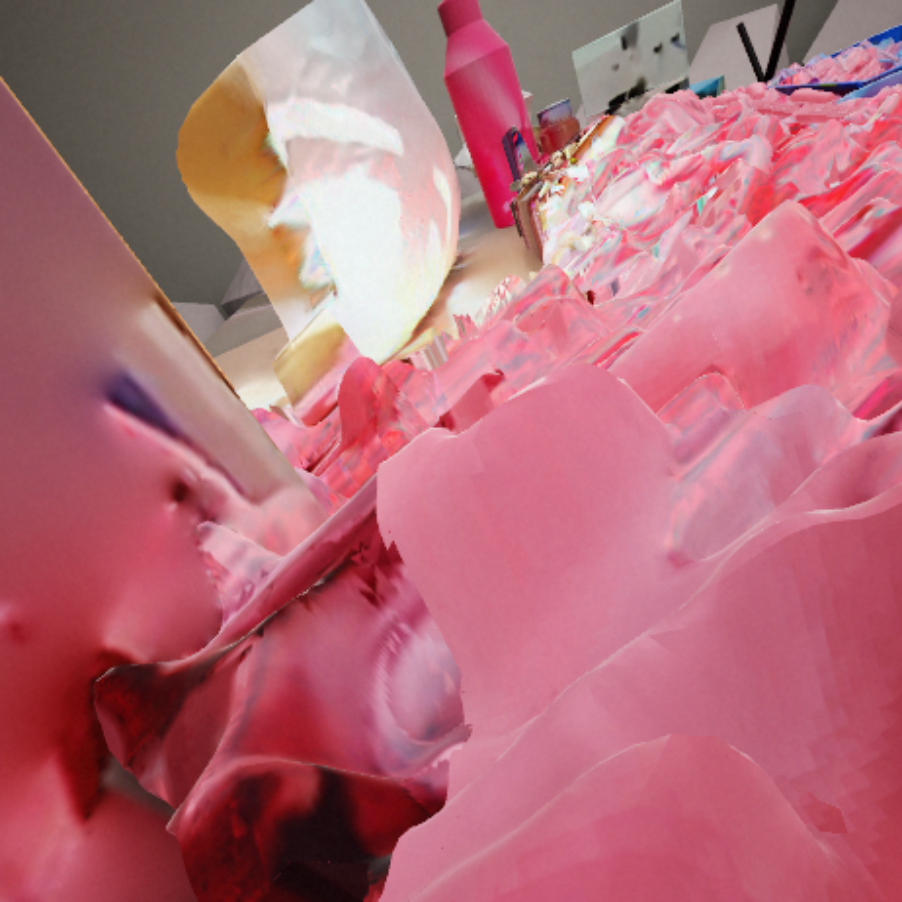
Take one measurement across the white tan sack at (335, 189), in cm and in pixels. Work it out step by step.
Physical size ≈ 30.8 cm
Opposite edges: (242, 253), (435, 121)
Size in pixels = √((435 - 242)² + (253 - 121)²) = 234 px
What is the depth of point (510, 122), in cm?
91.6
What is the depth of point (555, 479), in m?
0.140
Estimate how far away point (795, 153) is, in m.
0.400
